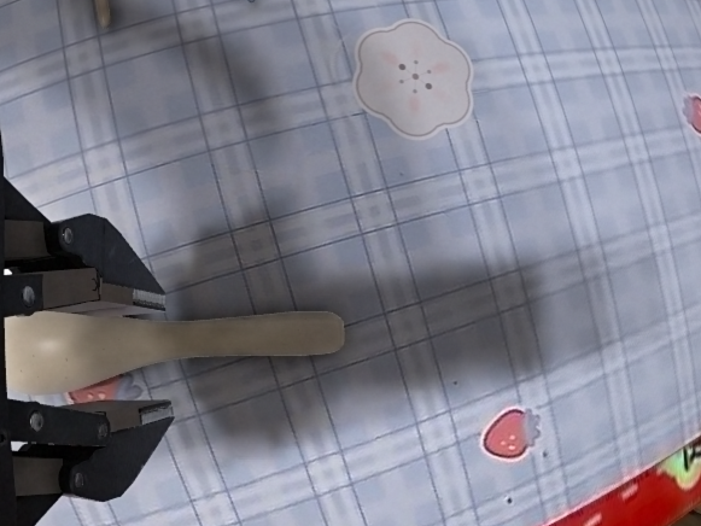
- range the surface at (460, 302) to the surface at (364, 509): 10.2 cm
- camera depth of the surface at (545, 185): 24.7 cm
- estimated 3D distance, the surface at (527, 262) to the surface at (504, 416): 7.4 cm
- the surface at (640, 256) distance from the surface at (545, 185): 7.0 cm
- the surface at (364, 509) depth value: 22.0 cm
